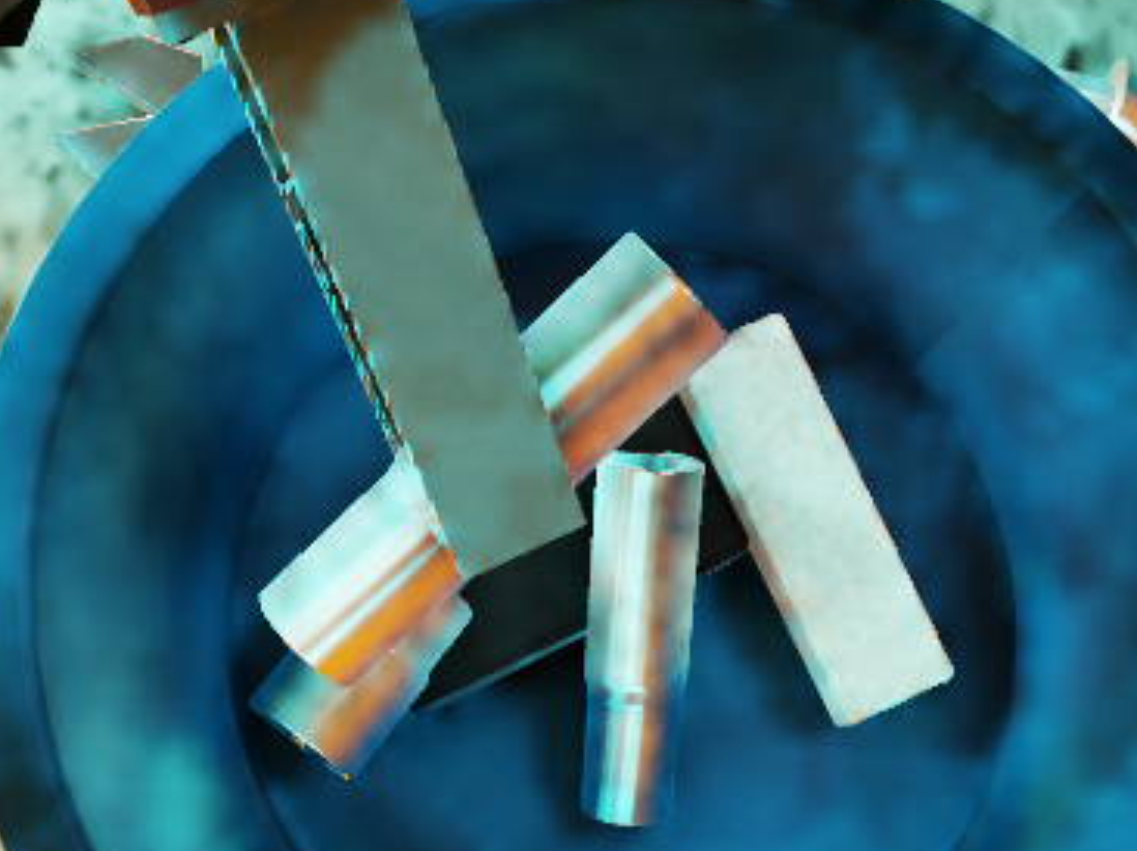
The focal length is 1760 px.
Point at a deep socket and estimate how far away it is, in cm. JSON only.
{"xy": [653, 545], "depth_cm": 35.7}
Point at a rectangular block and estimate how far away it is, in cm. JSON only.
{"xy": [843, 622], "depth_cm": 38.0}
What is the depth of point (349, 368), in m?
0.396
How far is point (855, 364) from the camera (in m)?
0.410
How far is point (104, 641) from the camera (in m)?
0.326
